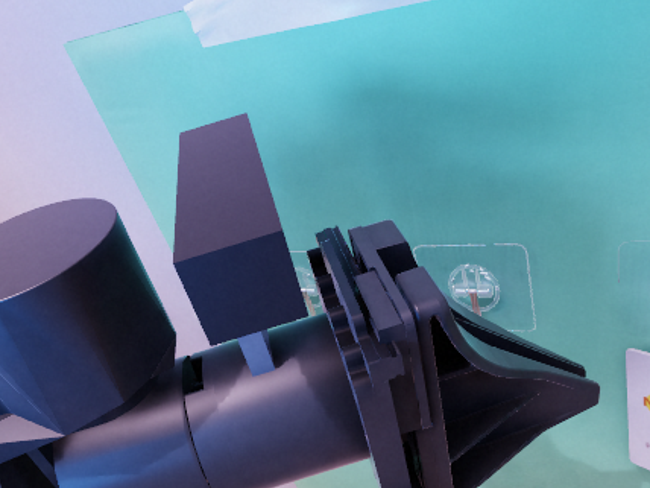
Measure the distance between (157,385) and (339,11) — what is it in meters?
0.168

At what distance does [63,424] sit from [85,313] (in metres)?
0.037

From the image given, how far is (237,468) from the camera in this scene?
0.178 metres

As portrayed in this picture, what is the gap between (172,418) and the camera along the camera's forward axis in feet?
0.583

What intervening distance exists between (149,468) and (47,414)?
0.042 meters

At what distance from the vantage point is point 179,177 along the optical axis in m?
0.157

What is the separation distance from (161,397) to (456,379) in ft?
0.351

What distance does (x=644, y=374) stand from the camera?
0.280 m

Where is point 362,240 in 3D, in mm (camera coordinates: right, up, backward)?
(13, 1, -195)

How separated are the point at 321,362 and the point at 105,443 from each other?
0.078m

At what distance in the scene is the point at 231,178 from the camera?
0.485ft

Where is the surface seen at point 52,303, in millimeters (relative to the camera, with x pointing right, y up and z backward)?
(-70, -16, -135)

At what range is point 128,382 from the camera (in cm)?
15.8

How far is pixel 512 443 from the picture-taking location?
22.4cm

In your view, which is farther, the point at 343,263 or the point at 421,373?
the point at 343,263

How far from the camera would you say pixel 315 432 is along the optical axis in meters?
0.178

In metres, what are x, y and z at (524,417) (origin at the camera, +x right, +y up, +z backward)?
(0.082, -0.072, -0.224)

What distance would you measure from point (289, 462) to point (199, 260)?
97 millimetres

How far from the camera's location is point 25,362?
13.9 cm
